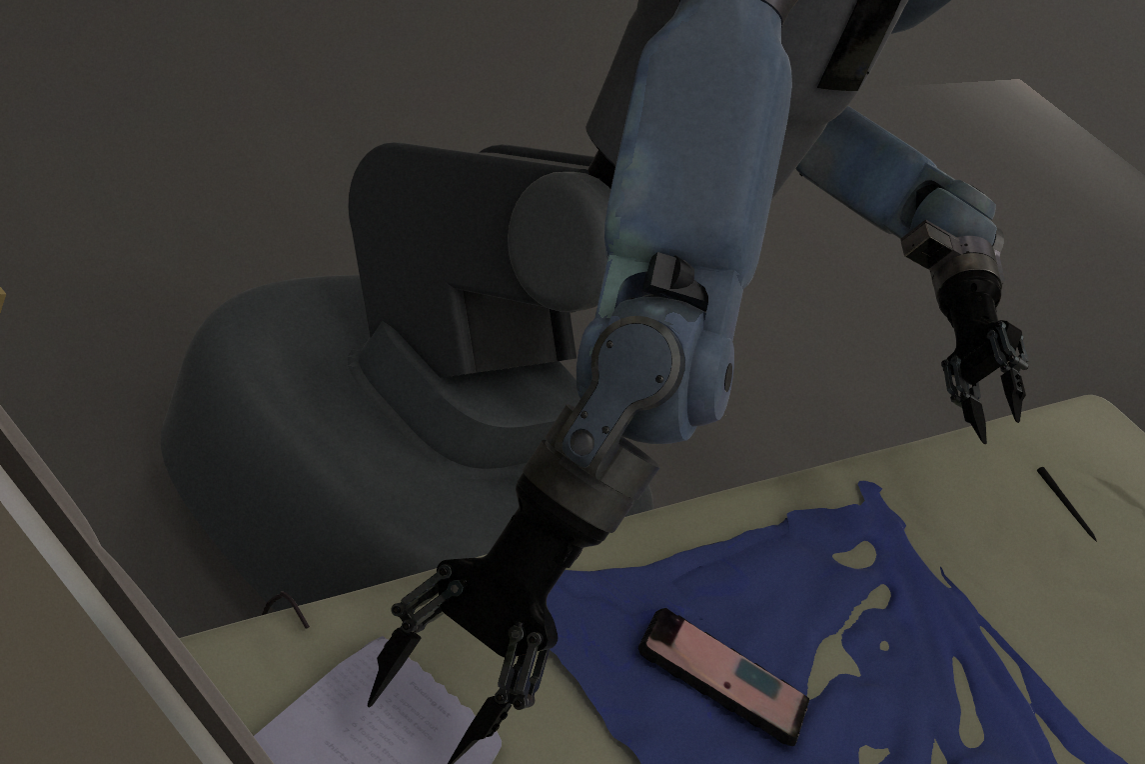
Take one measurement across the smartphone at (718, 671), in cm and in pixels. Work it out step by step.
Real size ≈ 16.3 cm
Endpoints: (647, 627), (802, 723)
Size in pixels = √((802 − 647)² + (723 − 627)²) = 182 px
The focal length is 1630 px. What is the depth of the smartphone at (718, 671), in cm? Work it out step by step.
Depth = focal length × real size / size in pixels = 1630 × 16.3 / 182 = 146.0 cm
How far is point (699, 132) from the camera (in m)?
1.05
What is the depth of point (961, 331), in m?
1.80
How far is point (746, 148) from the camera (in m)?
1.04
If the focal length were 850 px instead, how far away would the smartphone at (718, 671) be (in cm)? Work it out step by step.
Depth = focal length × real size / size in pixels = 850 × 16.3 / 182 = 76.1 cm
